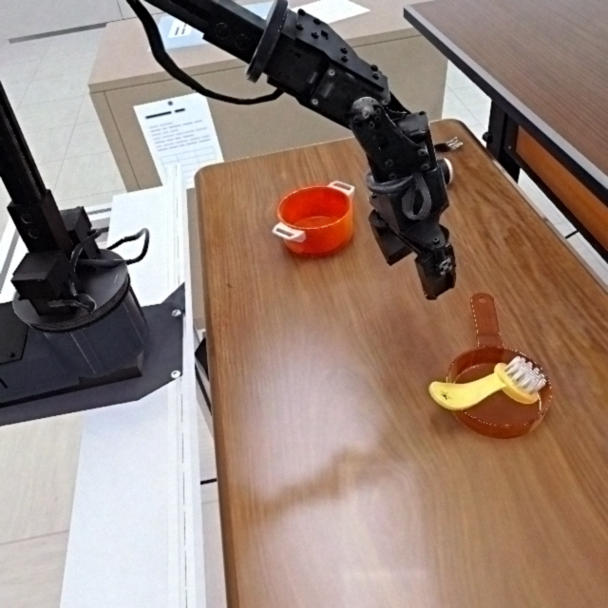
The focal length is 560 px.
The scene depth at the orange container located at (321,224) is 683 mm.
Along the camera's viewing axis, the spot at (373,370) is 516 mm out.
Of the spot at (271,247) and the yellow brush located at (519,386), the shallower in depth is the yellow brush located at (519,386).
From the viewpoint of this photo, the spot at (444,470) is 437 mm away.
From where the picture was taken, the spot at (443,462) is about 443 mm away.
Measured from the camera, the spot at (490,533) is 399 mm away.
